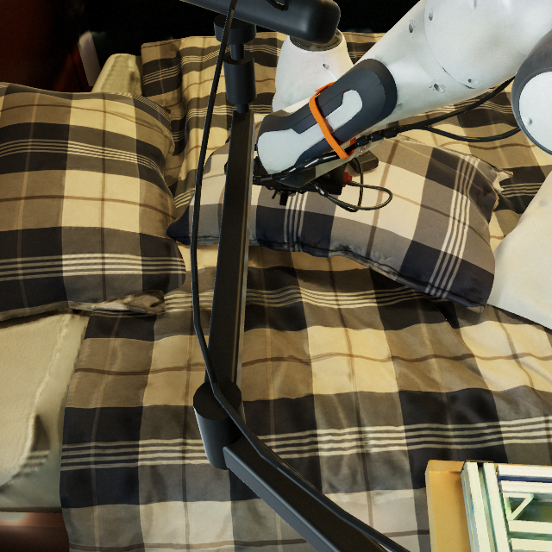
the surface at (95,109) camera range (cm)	147.1
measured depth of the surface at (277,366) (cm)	109.2
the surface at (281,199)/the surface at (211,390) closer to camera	surface at (211,390)
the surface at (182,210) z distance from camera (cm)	138.3
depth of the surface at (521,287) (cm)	115.4
